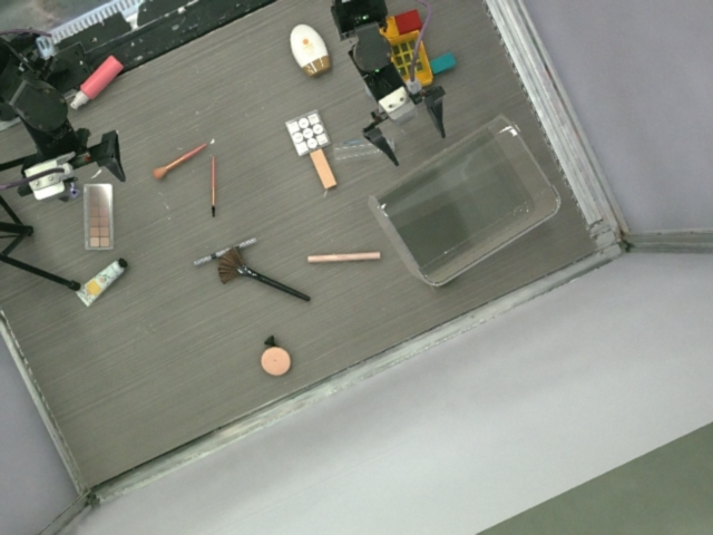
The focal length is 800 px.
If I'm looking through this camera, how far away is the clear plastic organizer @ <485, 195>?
about 1.24 meters
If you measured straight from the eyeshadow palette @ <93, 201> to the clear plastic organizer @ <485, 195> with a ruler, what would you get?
about 0.77 meters
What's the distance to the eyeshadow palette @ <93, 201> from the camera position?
about 1.55 meters
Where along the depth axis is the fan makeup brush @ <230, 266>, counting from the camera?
about 1.55 meters
